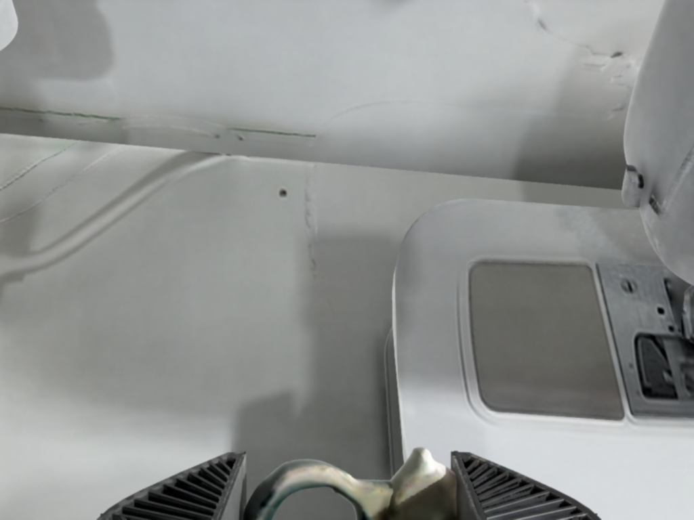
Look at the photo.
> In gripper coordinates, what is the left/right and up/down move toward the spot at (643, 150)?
10.3 centimetres to the right, 8.9 centimetres up
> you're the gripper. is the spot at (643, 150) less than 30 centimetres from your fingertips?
yes
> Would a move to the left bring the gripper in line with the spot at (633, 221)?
no
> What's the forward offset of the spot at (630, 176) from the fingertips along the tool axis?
approximately 8.3 centimetres
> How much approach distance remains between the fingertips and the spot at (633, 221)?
approximately 19.6 centimetres
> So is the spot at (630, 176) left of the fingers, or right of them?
right
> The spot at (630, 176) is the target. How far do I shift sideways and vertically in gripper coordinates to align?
9.9 centimetres to the right, 8.0 centimetres up
